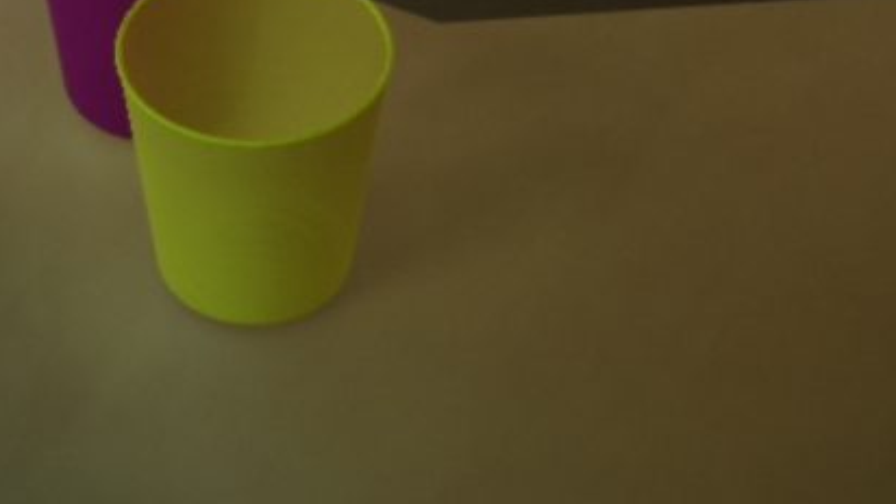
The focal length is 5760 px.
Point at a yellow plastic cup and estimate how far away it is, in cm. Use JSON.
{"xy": [233, 87], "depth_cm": 163.7}
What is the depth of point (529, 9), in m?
1.370
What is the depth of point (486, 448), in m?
1.585
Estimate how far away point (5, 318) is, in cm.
162.7
